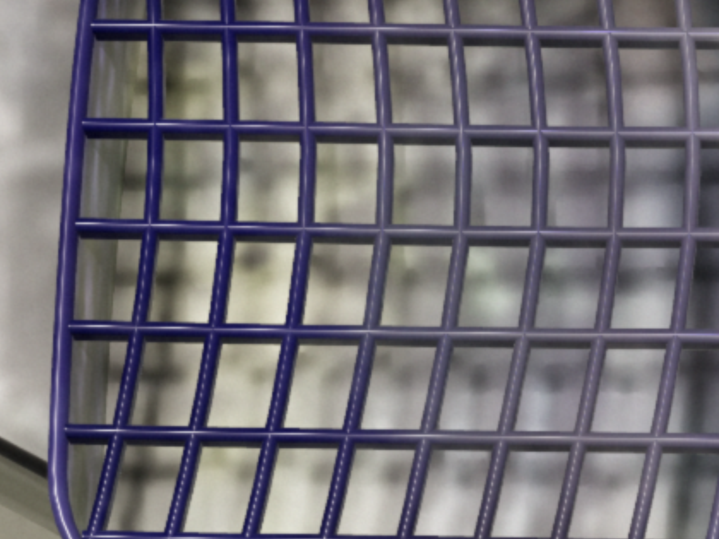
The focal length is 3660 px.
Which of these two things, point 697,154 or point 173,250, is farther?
point 173,250

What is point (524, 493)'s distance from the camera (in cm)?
49.6

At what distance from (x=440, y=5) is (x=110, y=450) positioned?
0.096 meters

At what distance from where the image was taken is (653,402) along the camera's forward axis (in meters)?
0.499

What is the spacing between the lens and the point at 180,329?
46.5cm

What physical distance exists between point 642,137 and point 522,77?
0.050 meters

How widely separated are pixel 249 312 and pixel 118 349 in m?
0.019

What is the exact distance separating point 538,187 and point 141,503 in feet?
0.243

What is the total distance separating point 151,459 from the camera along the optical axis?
0.502 metres

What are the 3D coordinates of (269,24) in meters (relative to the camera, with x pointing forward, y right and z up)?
(0.479, -0.012, 0.032)

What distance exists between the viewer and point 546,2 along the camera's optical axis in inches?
20.51

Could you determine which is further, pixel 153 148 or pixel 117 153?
pixel 117 153

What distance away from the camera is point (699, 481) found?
0.494 m

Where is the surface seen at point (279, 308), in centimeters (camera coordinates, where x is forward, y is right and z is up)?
(50.8, -1.1, -0.5)

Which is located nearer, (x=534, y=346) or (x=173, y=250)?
(x=534, y=346)

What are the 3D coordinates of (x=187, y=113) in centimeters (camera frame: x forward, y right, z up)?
(51.9, -2.4, 2.2)

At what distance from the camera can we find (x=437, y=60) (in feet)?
1.703

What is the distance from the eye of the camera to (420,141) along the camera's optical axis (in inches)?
18.68

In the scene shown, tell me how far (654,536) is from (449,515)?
2.8 cm

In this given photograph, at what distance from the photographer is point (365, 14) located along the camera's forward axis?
52.2 centimetres

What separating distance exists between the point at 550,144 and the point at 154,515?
0.077 m
